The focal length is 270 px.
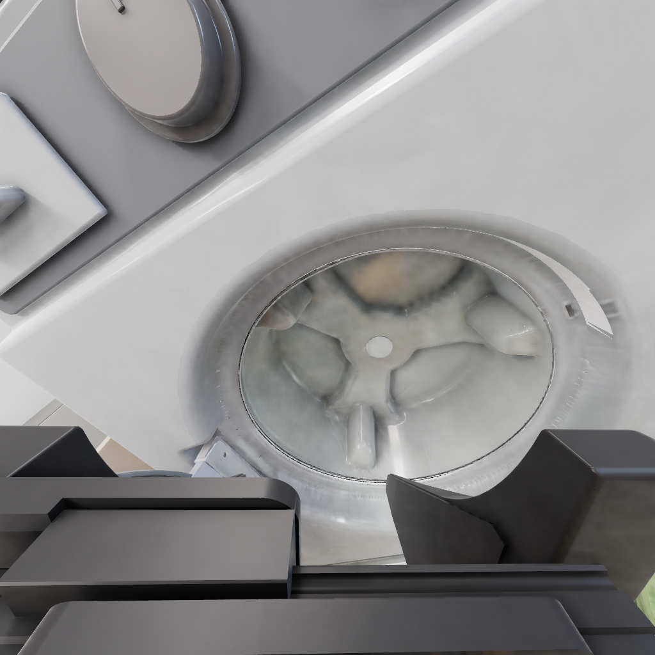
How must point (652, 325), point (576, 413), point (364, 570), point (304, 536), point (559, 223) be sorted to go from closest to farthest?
point (364, 570) → point (559, 223) → point (652, 325) → point (576, 413) → point (304, 536)

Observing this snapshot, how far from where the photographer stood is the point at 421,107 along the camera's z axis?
3.51 inches

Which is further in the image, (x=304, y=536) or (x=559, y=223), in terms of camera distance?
(x=304, y=536)

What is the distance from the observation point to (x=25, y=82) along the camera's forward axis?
10.3 centimetres

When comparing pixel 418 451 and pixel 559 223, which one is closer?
pixel 559 223

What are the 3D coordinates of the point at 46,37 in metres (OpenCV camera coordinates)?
(-0.101, -0.104, 0.096)

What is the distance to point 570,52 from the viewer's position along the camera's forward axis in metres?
0.081

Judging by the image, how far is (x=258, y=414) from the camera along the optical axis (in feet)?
0.784

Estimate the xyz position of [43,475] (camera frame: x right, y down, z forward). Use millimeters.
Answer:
(-44, 23, 42)

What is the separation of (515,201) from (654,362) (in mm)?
119

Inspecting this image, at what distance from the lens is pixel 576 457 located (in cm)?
4.4

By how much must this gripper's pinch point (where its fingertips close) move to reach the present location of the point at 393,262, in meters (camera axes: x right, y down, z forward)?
(0.065, -0.140, 0.095)

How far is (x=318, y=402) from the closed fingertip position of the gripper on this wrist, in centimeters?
18.1

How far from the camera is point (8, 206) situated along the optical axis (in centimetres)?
11.8

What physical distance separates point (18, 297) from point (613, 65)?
0.921ft

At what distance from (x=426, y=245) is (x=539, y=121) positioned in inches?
2.41

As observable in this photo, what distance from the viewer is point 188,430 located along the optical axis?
18.6 centimetres

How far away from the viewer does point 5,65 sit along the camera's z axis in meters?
0.101

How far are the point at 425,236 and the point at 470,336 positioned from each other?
15.8 centimetres

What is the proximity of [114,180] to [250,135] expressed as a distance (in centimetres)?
6.6

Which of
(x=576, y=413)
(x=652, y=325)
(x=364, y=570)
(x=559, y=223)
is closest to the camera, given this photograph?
(x=364, y=570)

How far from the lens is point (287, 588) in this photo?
0.028 metres

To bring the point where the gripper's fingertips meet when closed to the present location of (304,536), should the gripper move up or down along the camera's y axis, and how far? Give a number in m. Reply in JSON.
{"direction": "down", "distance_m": 0.122}

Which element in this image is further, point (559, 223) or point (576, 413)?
point (576, 413)

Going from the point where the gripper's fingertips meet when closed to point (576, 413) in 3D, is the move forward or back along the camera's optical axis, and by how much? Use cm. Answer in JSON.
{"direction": "forward", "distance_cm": 4.1}

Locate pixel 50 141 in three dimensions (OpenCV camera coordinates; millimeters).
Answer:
(-116, -78, 113)

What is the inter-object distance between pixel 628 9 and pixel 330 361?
0.273 metres
